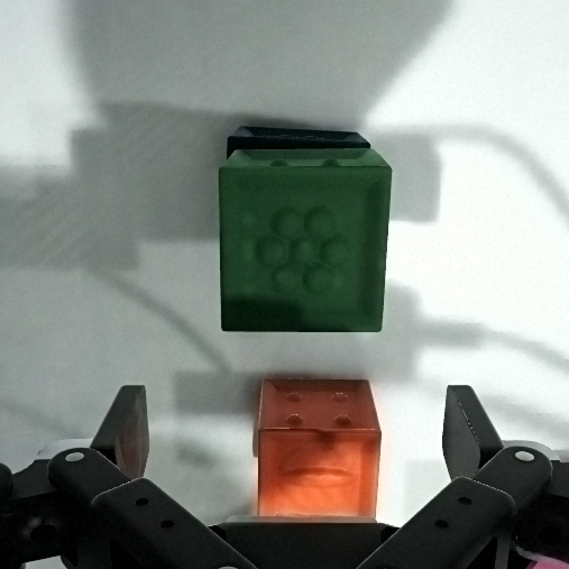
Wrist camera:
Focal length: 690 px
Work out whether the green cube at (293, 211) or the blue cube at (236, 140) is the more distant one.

the blue cube

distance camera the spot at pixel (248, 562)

~11.2 centimeters

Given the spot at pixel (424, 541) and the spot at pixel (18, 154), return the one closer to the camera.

the spot at pixel (424, 541)

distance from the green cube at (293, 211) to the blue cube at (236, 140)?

~5.8 centimeters

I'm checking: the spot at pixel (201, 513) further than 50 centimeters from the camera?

no

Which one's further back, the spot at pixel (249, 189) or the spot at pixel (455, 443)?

the spot at pixel (249, 189)

